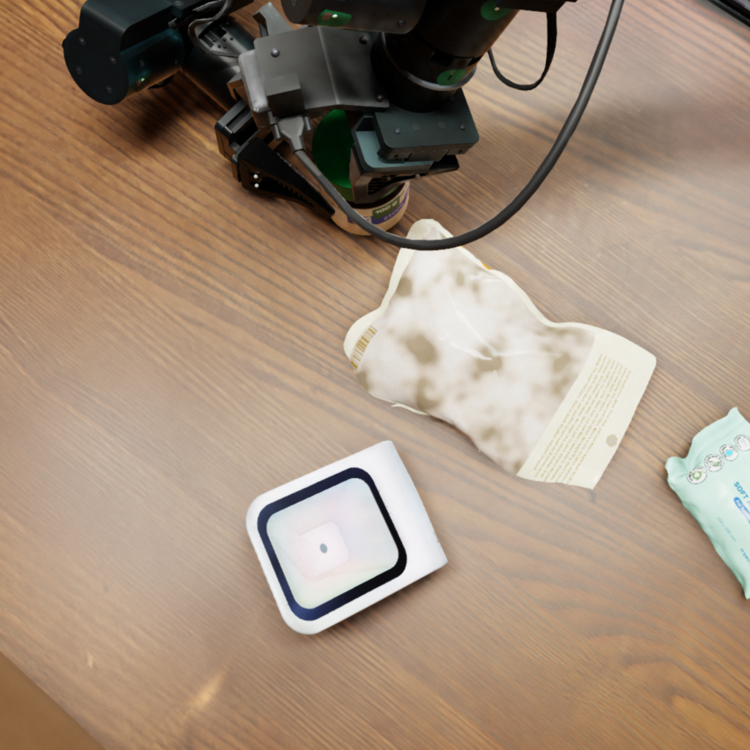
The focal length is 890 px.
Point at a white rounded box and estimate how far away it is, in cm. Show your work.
Location: (305, 546)
Endpoints: (264, 574), (423, 505)
Size in pixels = sqrt((423 - 264)^2 + (574 - 505)^2) = 173 px
Actual size: about 11.5 cm
Distance from the camera = focal length * actual size / size in pixels = 890 * 11.5 / 173 = 59.2 cm
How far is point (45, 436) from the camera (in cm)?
64.2
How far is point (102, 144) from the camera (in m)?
0.714
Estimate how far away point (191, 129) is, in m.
0.719
